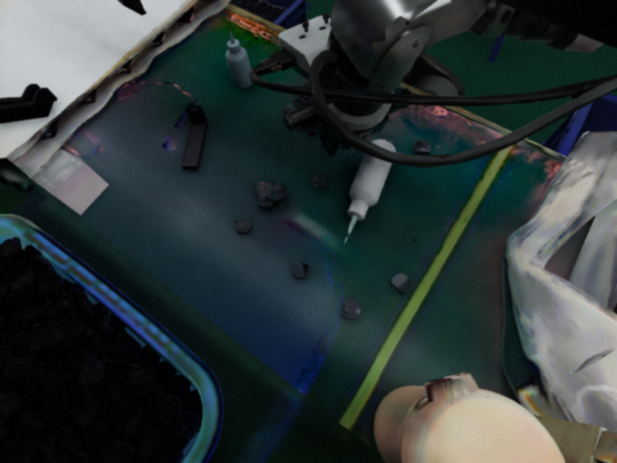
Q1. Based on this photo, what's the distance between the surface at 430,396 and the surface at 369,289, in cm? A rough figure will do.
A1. Around 17 centimetres.

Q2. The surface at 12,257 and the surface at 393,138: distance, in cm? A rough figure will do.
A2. Around 41 centimetres.

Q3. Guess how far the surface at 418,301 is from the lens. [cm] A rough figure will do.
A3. Around 33 centimetres.

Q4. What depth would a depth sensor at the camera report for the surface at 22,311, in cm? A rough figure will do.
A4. Around 29 centimetres.

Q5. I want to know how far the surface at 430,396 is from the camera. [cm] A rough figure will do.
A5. Around 17 centimetres.

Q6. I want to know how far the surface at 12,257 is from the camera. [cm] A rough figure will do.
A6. Around 31 centimetres.

